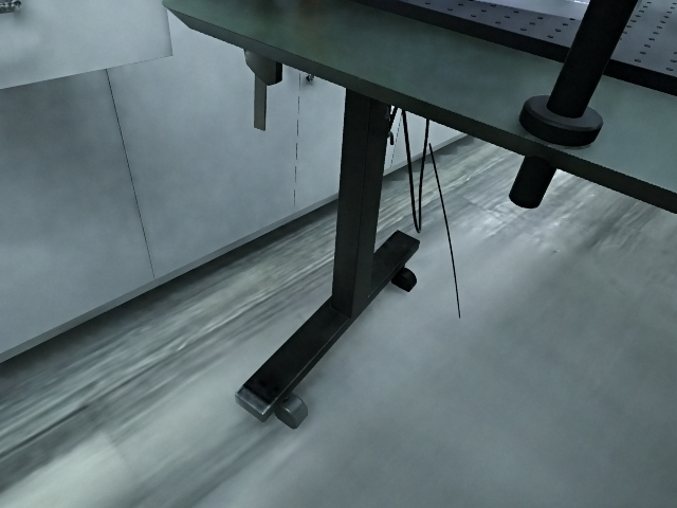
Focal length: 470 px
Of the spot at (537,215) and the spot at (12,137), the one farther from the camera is the spot at (537,215).
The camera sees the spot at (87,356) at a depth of 98.9 cm.
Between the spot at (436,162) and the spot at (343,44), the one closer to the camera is the spot at (343,44).
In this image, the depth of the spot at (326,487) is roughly 84.1 cm.
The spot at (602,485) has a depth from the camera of 89.5 cm.
